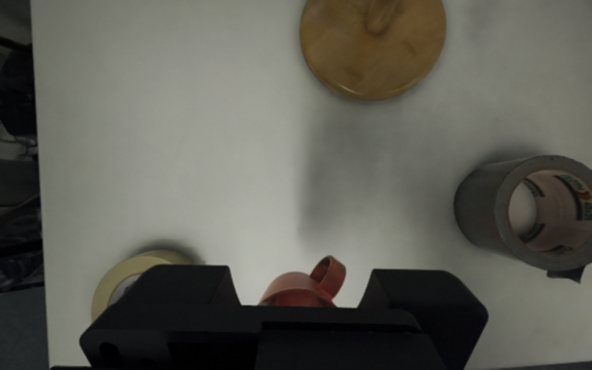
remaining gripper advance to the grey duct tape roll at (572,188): 0.077 meters
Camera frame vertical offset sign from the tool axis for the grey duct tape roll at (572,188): up
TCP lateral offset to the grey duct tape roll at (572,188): right 0.255 meters
